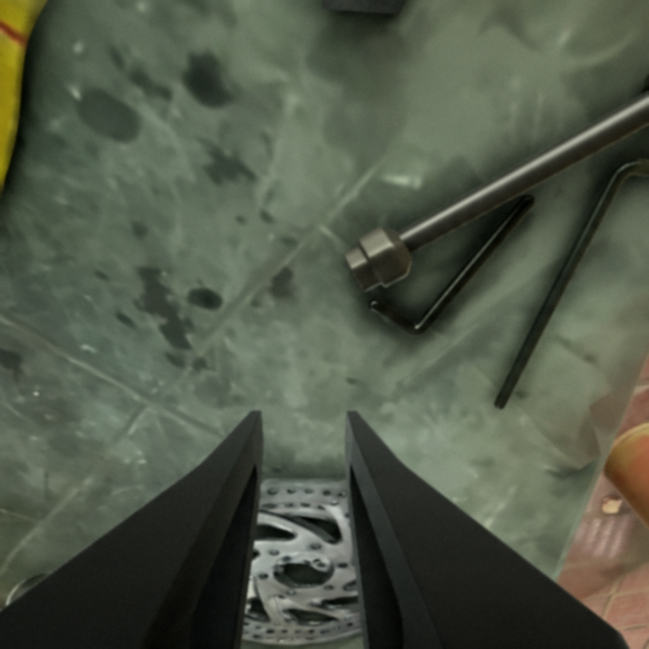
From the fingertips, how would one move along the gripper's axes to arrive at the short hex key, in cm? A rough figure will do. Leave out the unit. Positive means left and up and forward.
-6, 2, 5
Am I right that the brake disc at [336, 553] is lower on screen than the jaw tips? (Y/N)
Y
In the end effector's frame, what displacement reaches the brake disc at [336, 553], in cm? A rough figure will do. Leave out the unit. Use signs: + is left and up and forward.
-1, -15, 5
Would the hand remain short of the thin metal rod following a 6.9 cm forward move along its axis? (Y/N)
N
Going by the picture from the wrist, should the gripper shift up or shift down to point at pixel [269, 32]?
up
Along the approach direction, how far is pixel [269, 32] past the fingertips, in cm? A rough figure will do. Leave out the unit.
6
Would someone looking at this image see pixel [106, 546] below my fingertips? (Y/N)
Y
